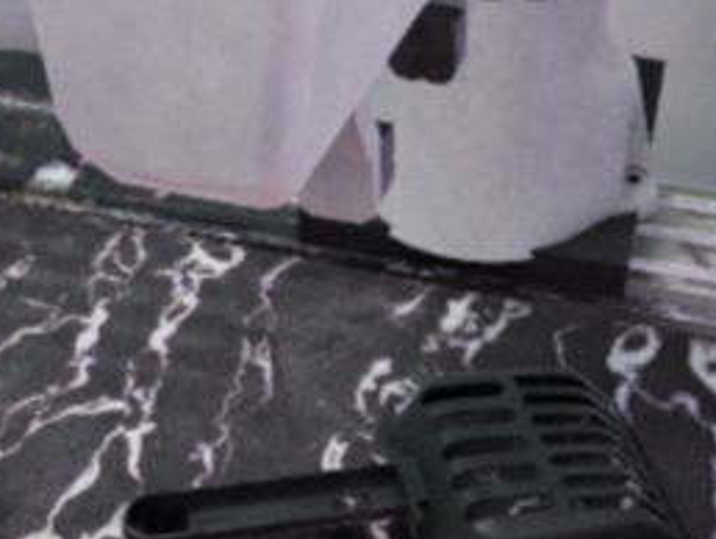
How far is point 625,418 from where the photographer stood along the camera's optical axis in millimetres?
628

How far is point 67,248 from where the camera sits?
72.1cm

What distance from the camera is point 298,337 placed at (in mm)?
670

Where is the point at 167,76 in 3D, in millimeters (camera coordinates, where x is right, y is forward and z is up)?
(-28, 207, 29)

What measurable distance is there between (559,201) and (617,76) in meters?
0.069

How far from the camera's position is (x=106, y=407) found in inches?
25.06

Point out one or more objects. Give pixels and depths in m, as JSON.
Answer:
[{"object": "black litter scoop", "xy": [428, 501], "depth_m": 0.558}]

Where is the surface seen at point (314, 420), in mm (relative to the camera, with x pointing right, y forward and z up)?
(-18, 629, -67)

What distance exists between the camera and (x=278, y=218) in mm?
740

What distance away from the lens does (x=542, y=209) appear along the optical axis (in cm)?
67.8

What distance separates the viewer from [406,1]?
0.839ft

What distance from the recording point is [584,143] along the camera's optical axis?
0.669m

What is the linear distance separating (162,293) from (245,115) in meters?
0.496
